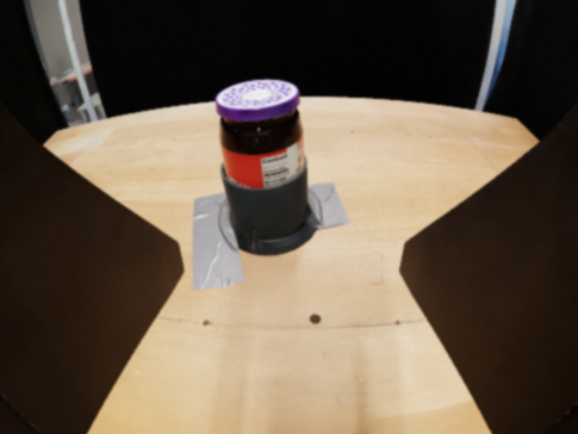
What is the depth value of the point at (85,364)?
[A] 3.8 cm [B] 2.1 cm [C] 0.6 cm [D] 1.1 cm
A
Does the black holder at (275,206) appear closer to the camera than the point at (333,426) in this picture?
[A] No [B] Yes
A
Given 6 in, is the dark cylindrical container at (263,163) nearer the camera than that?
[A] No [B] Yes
A
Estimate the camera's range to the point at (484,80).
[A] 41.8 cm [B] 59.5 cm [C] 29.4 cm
B
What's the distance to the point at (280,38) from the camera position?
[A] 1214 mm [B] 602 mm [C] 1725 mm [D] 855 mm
B
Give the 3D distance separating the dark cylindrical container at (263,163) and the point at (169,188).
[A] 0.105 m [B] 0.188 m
B
